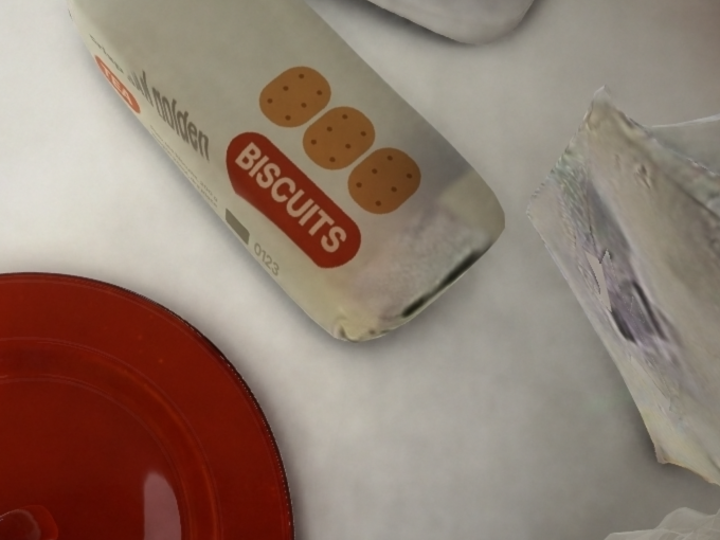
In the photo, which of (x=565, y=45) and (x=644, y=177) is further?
(x=565, y=45)

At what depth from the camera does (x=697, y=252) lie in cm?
16.2

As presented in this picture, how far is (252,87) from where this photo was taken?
10.75 inches

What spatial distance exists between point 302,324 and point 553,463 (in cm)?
14.4

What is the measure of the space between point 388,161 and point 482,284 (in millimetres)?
98

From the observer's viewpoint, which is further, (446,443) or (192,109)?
(446,443)

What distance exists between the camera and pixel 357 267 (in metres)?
0.253

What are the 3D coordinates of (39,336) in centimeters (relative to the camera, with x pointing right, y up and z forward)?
(-15.4, -3.2, 28.5)

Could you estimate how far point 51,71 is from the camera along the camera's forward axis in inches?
13.91

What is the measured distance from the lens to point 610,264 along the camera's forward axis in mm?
216

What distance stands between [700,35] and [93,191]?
39.2 centimetres

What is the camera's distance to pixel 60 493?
0.276 metres

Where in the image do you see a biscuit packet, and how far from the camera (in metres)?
(299, 146), 0.265 metres

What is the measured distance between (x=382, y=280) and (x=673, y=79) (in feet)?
0.851

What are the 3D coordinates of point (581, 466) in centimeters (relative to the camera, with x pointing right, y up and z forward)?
(11.1, -9.8, 29.7)

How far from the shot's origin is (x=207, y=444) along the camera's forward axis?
27.5 cm

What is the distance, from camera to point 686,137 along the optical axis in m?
0.151
